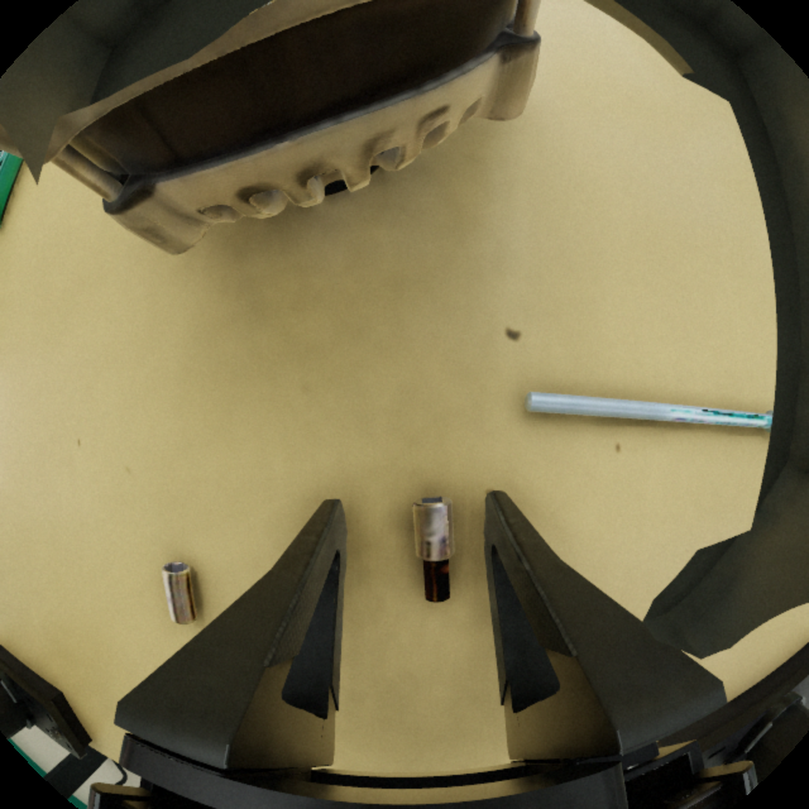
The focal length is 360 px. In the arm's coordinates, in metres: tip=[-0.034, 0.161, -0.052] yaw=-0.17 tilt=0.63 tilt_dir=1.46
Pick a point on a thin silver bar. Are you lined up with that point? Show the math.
Thin silver bar: at (732, 419)
Where the gripper would land, going straight down: (414, 504)
Gap right in the image ≈ 0.130 m
Gap up in the image ≈ 0.021 m
Image right, in the arm's axes = (cos(yaw), sin(yaw)) = (cos(-0.17), sin(-0.17)) = (0.986, -0.169)
Image up, in the arm's axes = (-sin(yaw), cos(yaw)) = (0.169, 0.986)
Move = gap right × image right + gap up × image up = 0.130 × (0.986, -0.169) + 0.021 × (0.169, 0.986) = (0.132, -0.001) m
Goal = tip + move = (-0.034, 0.161) + (0.132, -0.001) = (0.098, 0.160) m
Distance to move = √(0.132² + (-0.001)²) = 0.132 m
Lined up (within 0.02 m)? 0.132 ≥ 0.02, so no
